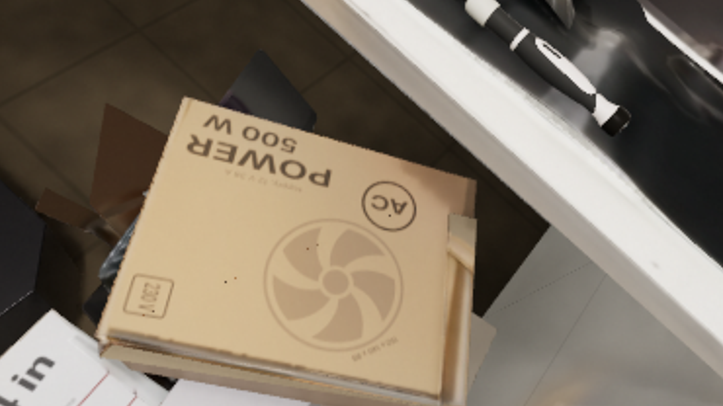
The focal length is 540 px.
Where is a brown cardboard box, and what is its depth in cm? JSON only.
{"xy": [385, 315], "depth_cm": 36.9}
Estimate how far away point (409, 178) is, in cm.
41.7
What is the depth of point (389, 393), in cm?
34.9
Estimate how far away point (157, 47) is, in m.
1.080
